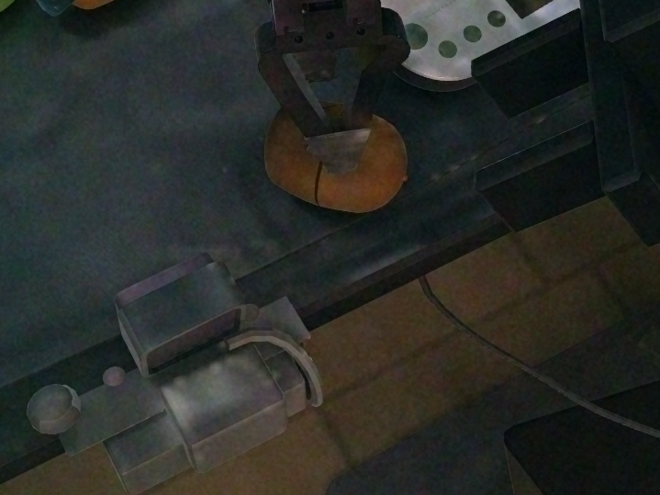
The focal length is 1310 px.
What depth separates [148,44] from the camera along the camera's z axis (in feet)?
2.097

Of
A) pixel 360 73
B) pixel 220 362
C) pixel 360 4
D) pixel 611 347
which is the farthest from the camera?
pixel 611 347

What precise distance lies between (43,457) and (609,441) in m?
0.387

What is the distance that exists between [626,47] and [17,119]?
35.7 cm

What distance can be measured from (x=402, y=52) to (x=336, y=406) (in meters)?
0.927

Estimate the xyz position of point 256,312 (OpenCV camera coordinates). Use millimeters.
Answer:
(-31, 28, 556)

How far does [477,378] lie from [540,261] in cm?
16.4

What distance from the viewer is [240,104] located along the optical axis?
619 mm

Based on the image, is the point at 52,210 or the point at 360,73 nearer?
the point at 360,73

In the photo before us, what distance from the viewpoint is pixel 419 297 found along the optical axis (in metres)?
1.435

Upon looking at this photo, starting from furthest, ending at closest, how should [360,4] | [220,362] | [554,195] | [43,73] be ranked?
[43,73], [220,362], [360,4], [554,195]

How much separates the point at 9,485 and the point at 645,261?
72.2 centimetres

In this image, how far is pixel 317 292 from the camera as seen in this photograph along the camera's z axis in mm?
565

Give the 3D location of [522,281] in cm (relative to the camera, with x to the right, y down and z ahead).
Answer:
(21.2, 3.7, 144.3)

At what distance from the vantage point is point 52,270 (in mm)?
572

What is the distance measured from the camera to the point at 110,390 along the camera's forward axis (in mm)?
539

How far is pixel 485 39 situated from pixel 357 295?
0.134m

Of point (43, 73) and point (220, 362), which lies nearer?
point (220, 362)

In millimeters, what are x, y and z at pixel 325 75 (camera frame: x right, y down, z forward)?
(-2, -76, 578)

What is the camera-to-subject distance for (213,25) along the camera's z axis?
645mm

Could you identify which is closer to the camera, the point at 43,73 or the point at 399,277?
the point at 399,277

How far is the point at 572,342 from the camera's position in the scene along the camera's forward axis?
1403 mm

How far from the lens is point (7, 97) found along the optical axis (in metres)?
0.623
